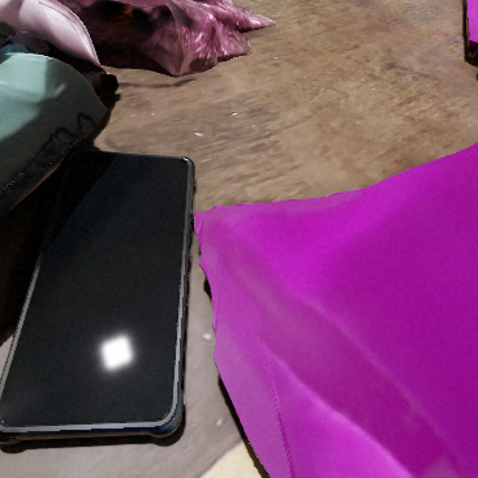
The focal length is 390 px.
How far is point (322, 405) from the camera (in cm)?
18.5
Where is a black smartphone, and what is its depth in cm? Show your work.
Position in the image: (112, 292)
Edge pixels: (82, 437), (97, 151)
Size in the image = √((97 − 82)² + (437 − 151)²) = 286 px
True size ≈ 16.1 cm
Distance = focal length × true size / size in the image = 390 × 16.1 / 286 = 22.0 cm
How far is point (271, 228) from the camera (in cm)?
24.2
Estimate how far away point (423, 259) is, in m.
0.250
